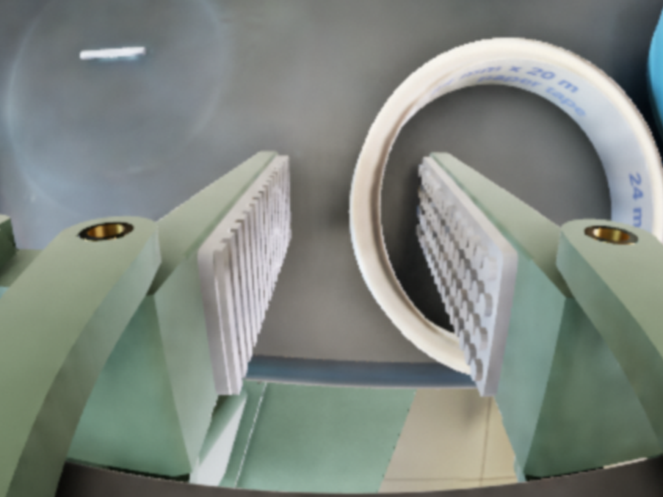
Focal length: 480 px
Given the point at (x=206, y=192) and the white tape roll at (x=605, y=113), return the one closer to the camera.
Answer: The point at (x=206, y=192) is nearer.
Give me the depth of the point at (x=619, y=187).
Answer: About 12.6 cm.
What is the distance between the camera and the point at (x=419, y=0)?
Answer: Depth: 13.4 cm.
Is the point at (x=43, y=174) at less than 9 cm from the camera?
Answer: no
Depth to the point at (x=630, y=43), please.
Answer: Roughly 13.1 cm.
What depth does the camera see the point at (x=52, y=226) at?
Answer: About 13.9 cm.
